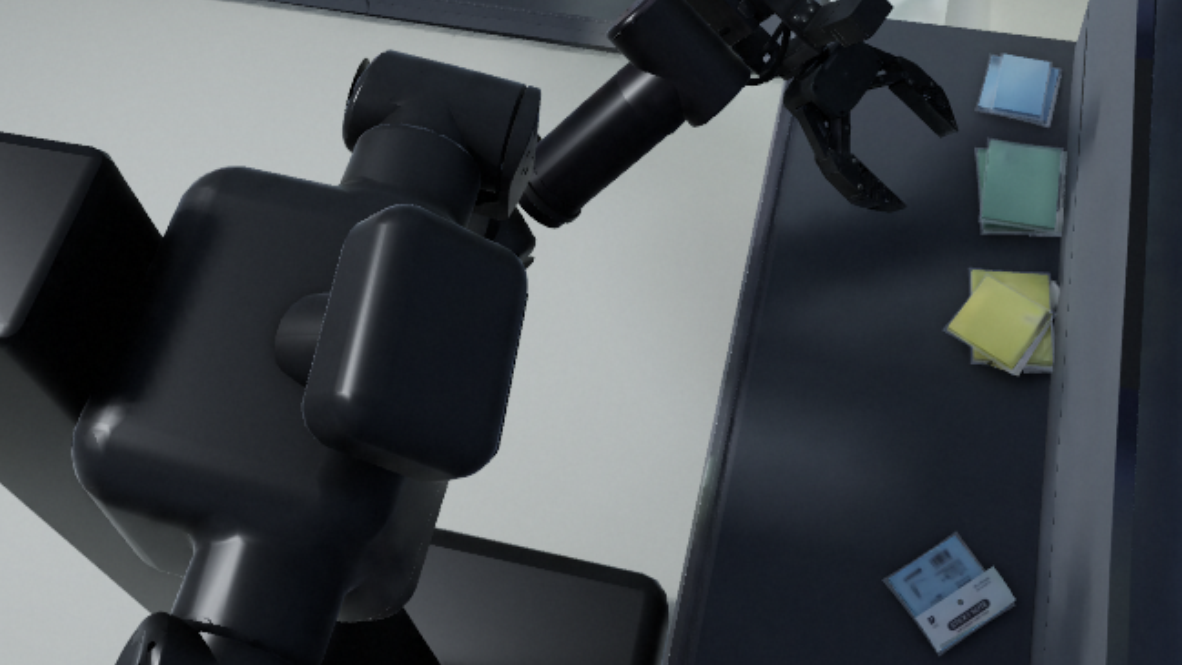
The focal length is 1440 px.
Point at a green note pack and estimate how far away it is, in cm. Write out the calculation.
Position in the image: (1017, 203)
Edges: (983, 180), (1065, 192)
Size in the image = √((1065 − 983)² + (192 − 180)²) = 83 px
Actual size ≈ 8.6 cm
Distance from the camera = focal length × actual size ÷ size in the image = 1440 × 8.6 ÷ 83 = 149.2 cm
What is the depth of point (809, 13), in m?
1.314
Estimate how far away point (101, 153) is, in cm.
95.2
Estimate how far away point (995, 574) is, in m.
1.331
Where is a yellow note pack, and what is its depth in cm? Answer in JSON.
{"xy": [993, 325], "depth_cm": 146.2}
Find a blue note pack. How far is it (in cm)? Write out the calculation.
Position in the image: (977, 593)
Edges: (911, 617), (984, 568)
Size in the image = √((984 − 911)² + (617 − 568)²) = 88 px
Actual size ≈ 8.4 cm
Distance from the camera = focal length × actual size ÷ size in the image = 1440 × 8.4 ÷ 88 = 137.5 cm
